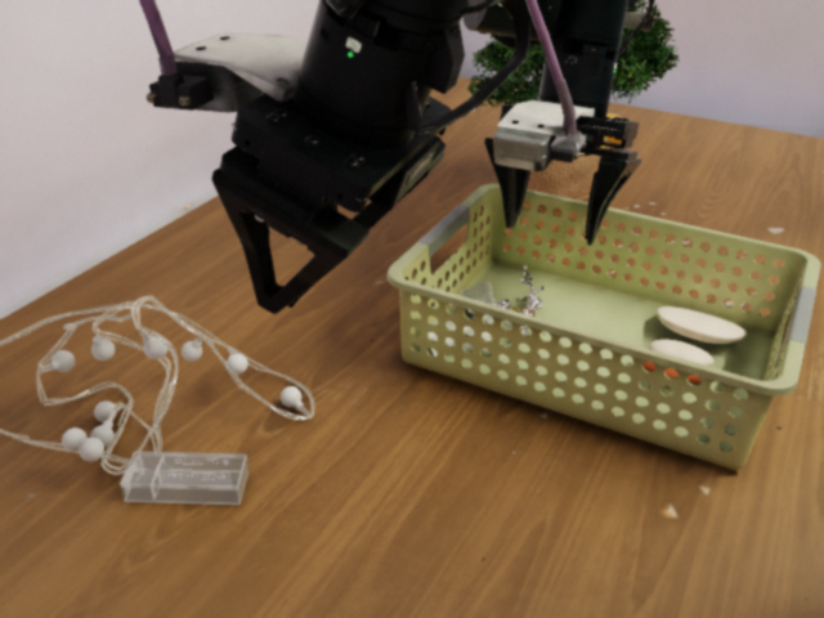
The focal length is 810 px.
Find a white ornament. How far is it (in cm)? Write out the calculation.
Location: (688, 328)
Endpoints: (656, 314), (742, 338)
Size in the image = sqrt((742 - 656)^2 + (338 - 314)^2) = 89 px
Physical size: about 7.1 cm
Depth = focal length * physical size / size in the image = 810 * 7.1 / 89 = 64.6 cm
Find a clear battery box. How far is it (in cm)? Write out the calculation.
Location: (160, 477)
Endpoints: (122, 476), (246, 479)
Size in the image = sqrt((246 - 122)^2 + (479 - 476)^2) = 124 px
Physical size: about 8.0 cm
Depth = focal length * physical size / size in the image = 810 * 8.0 / 124 = 52.3 cm
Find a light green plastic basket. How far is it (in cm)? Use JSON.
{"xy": [590, 303], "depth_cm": 74.1}
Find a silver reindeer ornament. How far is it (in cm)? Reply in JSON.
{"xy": [532, 303], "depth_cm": 70.5}
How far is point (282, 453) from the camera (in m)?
0.571
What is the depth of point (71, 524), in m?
0.513
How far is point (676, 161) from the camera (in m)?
1.043
